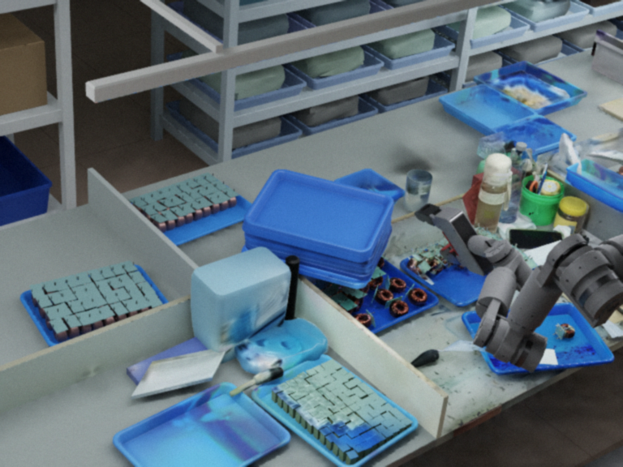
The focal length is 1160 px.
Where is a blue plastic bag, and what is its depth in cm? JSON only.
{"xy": [263, 353], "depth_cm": 277.7}
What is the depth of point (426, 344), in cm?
295.2
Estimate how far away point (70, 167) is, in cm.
428.5
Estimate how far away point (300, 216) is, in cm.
295.4
